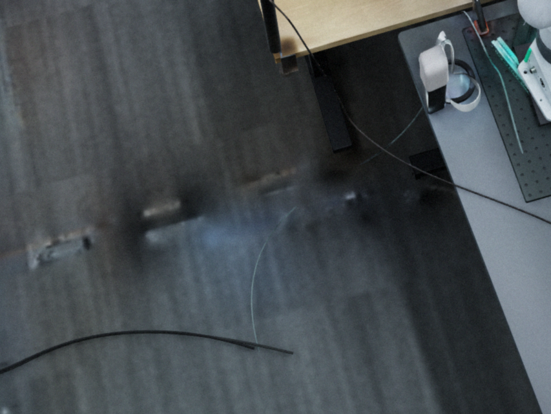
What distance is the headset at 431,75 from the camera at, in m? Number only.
2.27

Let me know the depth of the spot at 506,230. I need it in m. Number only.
2.34

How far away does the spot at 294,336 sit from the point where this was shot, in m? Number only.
3.09

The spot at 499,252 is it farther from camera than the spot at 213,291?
no

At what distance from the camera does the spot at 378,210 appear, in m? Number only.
3.18

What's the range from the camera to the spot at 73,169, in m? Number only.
3.36

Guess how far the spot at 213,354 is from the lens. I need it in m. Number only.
3.10

